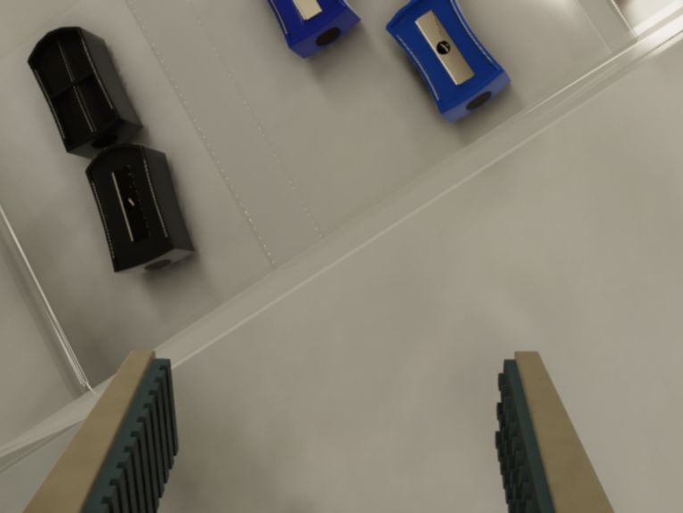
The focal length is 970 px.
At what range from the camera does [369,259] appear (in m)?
0.274

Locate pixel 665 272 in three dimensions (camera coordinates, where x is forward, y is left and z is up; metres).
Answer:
(0.249, -0.084, -0.004)

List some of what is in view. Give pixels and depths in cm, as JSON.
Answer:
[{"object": "black sharpener", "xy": [84, 90], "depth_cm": 28.9}, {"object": "blue sharpener", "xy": [449, 83], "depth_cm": 25.6}]

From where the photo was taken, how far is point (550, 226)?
0.259 meters

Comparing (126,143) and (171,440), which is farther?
(126,143)

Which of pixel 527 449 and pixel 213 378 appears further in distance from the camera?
pixel 213 378

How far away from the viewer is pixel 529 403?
15.6 centimetres

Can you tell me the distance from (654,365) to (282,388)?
10.3cm

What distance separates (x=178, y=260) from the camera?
28.9 cm

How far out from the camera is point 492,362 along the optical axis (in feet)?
0.857

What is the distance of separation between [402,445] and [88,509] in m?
0.144

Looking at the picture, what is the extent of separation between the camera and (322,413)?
275mm

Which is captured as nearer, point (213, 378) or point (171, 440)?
point (171, 440)

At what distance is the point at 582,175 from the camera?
25.7cm

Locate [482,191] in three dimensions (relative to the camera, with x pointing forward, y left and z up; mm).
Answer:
(265, -39, 18)

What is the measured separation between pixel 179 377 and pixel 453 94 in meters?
0.115

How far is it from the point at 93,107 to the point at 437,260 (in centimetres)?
11.0

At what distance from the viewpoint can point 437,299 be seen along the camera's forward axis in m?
0.267
